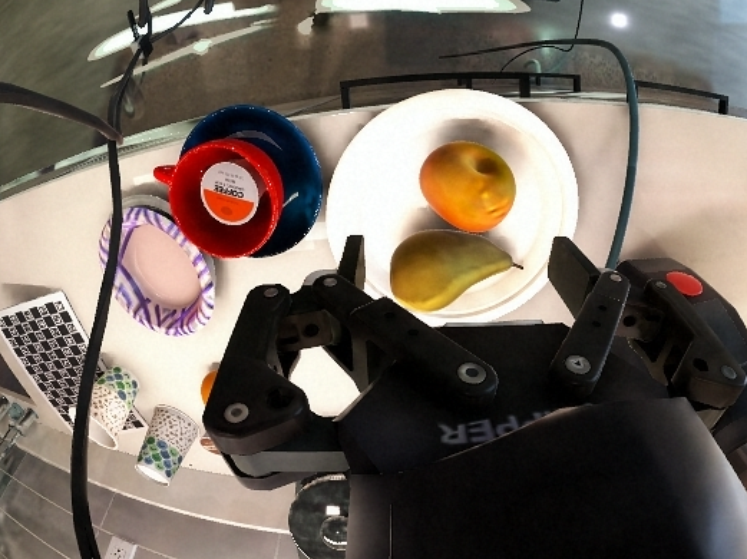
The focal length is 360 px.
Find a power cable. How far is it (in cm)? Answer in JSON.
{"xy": [611, 260], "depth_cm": 25.5}
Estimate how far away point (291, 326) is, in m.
0.11
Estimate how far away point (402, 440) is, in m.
0.06
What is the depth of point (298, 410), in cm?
6.8
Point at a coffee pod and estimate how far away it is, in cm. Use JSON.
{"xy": [218, 187], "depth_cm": 24.7}
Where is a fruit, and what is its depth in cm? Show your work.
Location: (482, 195)
Opposite edges: (434, 150), (503, 219)
Span in the image = √((503 − 434)² + (219 − 150)²) = 98 px
Physical span ≈ 7.1 cm
Distance from the camera = focal length × physical span / span in the image = 360 × 7.1 / 98 = 26.1 cm
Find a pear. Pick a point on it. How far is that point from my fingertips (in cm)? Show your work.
Where the fingertips would meet: at (456, 242), depth ≈ 17.2 cm
Pear: at (448, 260), depth ≈ 28.2 cm
Ahead = object depth − fingertip depth = 28.2 − 17.2 = 11.0 cm
Right of the fingertips ≈ 1.0 cm
Down from the fingertips ≈ 1.2 cm
Straight-line distance = √(ahead² + right² + down²) = √(11.0² + 1.0² + 1.2²) = 11.1 cm
